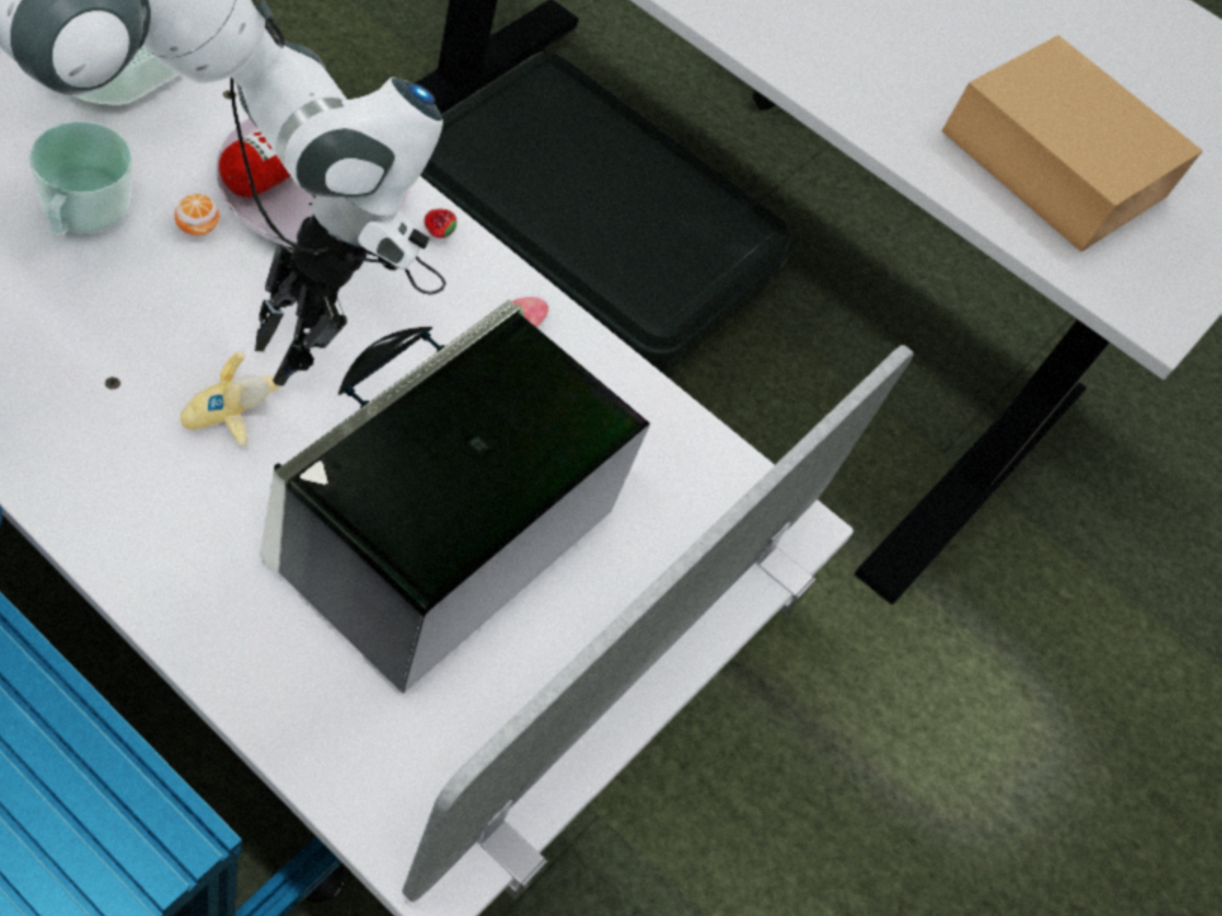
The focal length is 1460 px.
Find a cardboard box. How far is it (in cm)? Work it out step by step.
Location: (1047, 157)
Edge pixels: (984, 74), (1150, 207)
Span in the image = sqrt((1150 - 984)^2 + (207 - 74)^2) = 213 px
Physical span ≈ 29.0 cm
Distance = focal length * physical span / span in the image = 1460 * 29.0 / 213 = 198.8 cm
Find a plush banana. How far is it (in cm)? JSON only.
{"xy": [229, 404], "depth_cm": 174.7}
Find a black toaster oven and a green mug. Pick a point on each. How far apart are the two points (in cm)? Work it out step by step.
Black toaster oven: pixel (484, 436), depth ≈ 158.6 cm
Green mug: pixel (71, 177), depth ≈ 196.8 cm
Gap in the image plane ≈ 65.9 cm
Depth gap = 196.8 - 158.6 = 38.2 cm
Total distance = sqrt(gap in the image plane^2 + depth gap^2) = sqrt(65.9^2 + 38.2^2) = 76.2 cm
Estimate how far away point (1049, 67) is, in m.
2.013
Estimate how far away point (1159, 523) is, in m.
2.670
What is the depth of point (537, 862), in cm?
155.1
